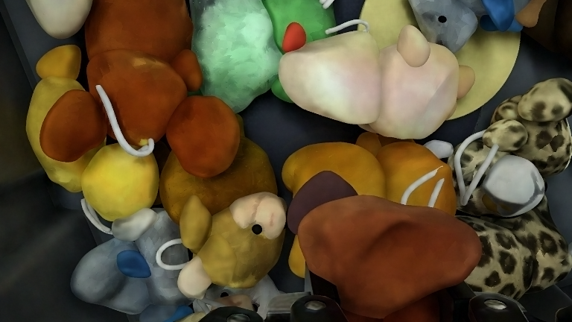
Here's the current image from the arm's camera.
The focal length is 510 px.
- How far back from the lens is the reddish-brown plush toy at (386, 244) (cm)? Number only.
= 13
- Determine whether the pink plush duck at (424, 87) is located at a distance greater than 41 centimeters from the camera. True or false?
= false
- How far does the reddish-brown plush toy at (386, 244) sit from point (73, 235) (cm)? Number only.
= 15
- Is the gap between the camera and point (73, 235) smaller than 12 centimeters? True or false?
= false
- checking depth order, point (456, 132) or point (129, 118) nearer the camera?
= point (129, 118)
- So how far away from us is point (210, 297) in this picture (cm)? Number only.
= 22
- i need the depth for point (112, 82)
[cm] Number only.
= 18
